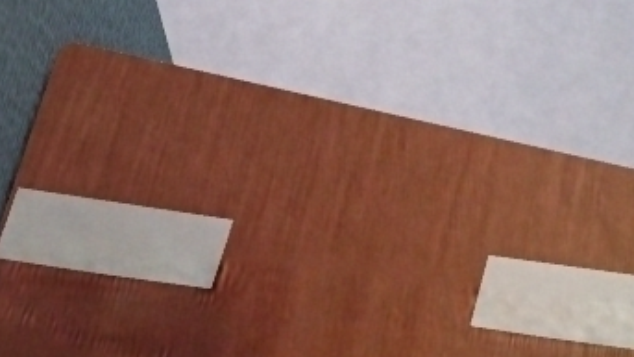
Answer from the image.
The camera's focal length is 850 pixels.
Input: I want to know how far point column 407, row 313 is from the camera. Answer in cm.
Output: 35.0 cm
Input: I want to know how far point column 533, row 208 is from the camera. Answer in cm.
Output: 36.3 cm
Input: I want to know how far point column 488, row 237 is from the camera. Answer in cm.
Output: 35.9 cm
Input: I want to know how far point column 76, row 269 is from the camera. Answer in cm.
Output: 34.5 cm
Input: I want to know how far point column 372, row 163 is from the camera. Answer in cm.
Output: 36.4 cm
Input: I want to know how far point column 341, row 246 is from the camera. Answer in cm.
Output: 35.4 cm
